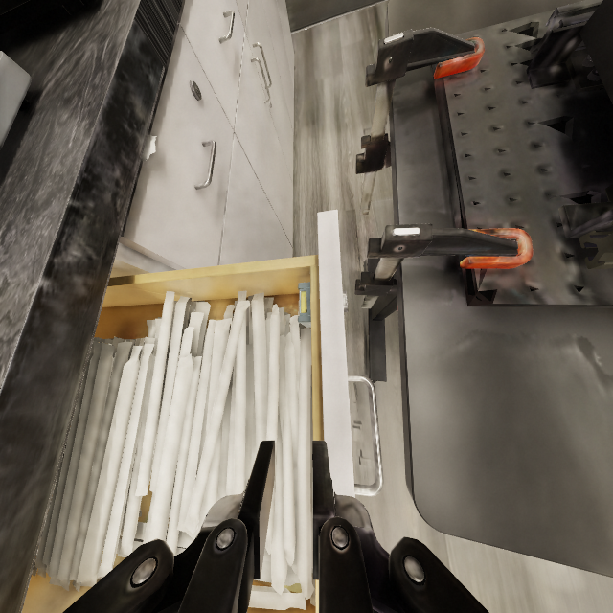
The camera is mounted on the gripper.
(1) Estimate the distance from the camera to the cabinet door located at x=250, y=204. Answer in mm.
Solution: 520
(2) Can you tell me whether the wrapped straw located at x=204, y=468 or point x=399, y=417 is closer to the camera?
Solution: wrapped straw located at x=204, y=468
(3) Tell me whether point x=556, y=86 is closer to the camera than the drawer located at x=207, y=22.
Solution: Yes.
(4) What's the camera's distance to point x=34, y=250, in mm?
Solution: 152
(5) Is it the case that point x=179, y=405 lies farther from the camera than point x=502, y=393?
Solution: Yes.
(6) Report the point-to-point distance between the wrapped straw located at x=204, y=468 and the drawer located at x=207, y=22. Answer in mm.
Solution: 792
(7) depth of point x=306, y=400
Answer in mm.
Solution: 195
